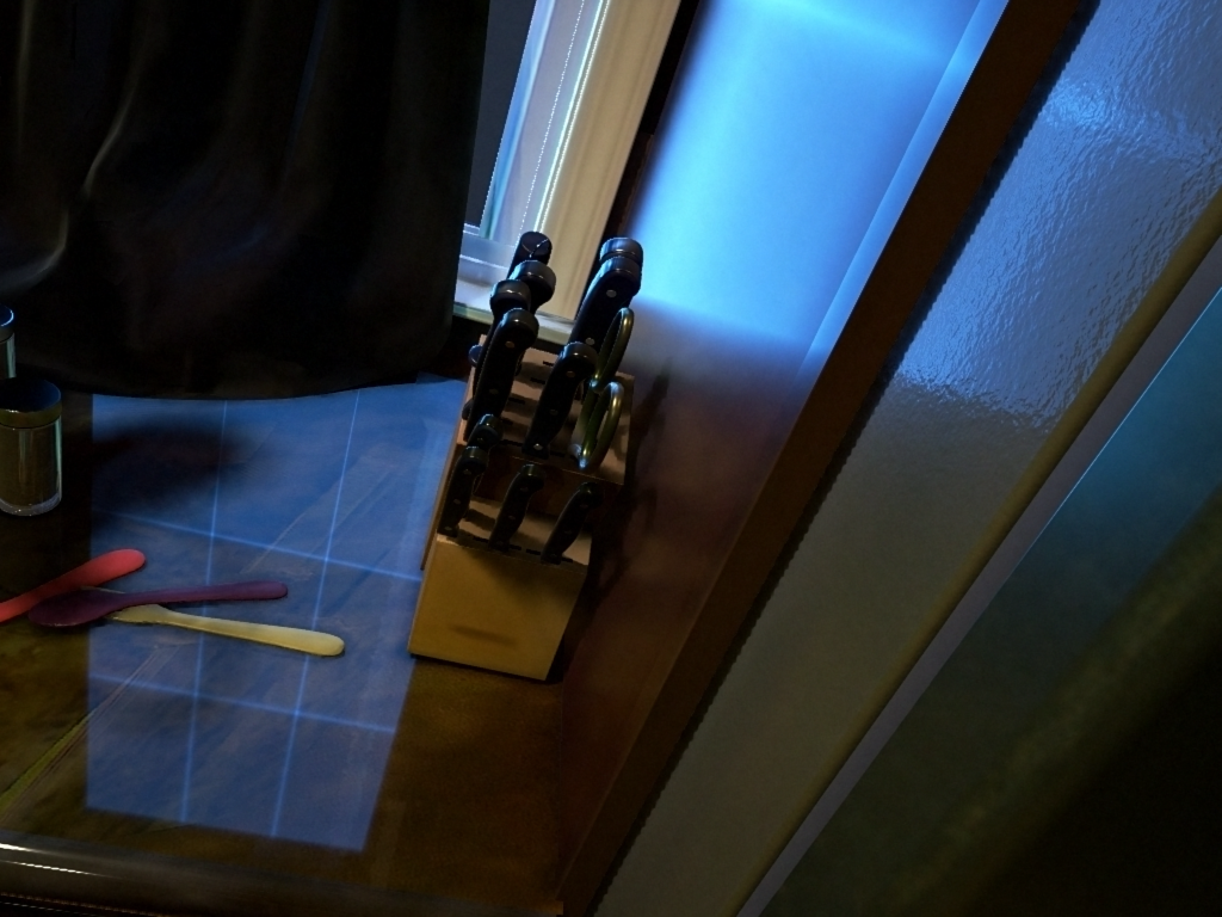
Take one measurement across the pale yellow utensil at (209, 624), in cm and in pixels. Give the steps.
Real size ≈ 14.6 cm
Endpoints: (121, 610), (343, 647)
Size in pixels = √((343 − 121)² + (647 − 610)²) = 225 px
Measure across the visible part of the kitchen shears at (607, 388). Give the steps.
Real size ≈ 9.4 cm
Endpoints: (580, 471), (633, 315)
Size in pixels = √((633 − 580)² + (471 − 315)²) = 165 px
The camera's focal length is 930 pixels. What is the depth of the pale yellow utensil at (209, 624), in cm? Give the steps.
Distance from the camera = focal length × real size / size in pixels = 930 × 14.6 / 225 = 60.3 cm
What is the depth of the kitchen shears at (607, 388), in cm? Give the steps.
Distance from the camera = focal length × real size / size in pixels = 930 × 9.4 / 165 = 53.0 cm
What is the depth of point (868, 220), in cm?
35.3
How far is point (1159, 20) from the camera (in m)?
0.259
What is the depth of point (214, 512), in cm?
72.8
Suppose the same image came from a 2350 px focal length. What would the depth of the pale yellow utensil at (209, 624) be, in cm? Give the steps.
Distance from the camera = focal length × real size / size in pixels = 2350 × 14.6 / 225 = 152.5 cm
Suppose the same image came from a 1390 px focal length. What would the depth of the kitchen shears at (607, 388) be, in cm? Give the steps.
Distance from the camera = focal length × real size / size in pixels = 1390 × 9.4 / 165 = 79.2 cm
